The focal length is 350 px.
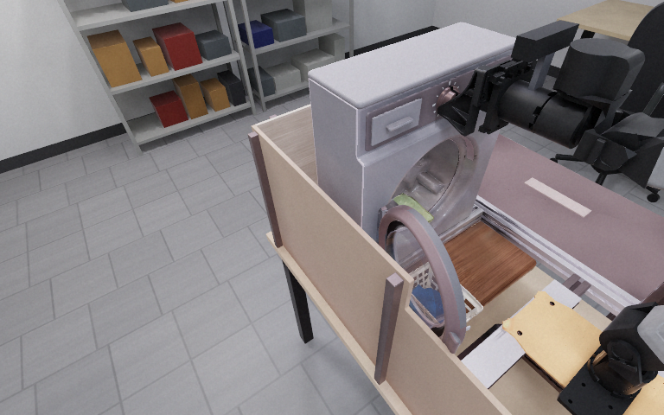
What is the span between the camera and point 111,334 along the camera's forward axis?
66.60 inches

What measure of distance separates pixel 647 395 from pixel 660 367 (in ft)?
0.463

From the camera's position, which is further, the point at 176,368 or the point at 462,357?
the point at 176,368

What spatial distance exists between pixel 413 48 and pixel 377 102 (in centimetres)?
19.2

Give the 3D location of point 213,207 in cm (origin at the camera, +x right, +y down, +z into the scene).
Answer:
(-78.4, 0.3, 229.8)

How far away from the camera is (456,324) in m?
0.478

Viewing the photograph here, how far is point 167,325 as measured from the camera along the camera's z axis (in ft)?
5.617

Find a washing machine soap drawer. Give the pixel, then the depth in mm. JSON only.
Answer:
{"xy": [389, 124], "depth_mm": 535}

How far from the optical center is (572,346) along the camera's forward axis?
601mm

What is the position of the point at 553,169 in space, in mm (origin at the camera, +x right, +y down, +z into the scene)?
(837, -145, 1304)

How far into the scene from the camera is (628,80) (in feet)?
1.231

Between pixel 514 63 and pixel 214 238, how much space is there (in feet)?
6.362

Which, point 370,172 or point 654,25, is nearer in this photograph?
point 370,172

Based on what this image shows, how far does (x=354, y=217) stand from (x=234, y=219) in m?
1.696

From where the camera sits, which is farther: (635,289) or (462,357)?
(635,289)

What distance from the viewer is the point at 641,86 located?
1.787 metres

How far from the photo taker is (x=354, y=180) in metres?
0.593

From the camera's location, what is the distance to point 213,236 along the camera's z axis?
2.118 metres
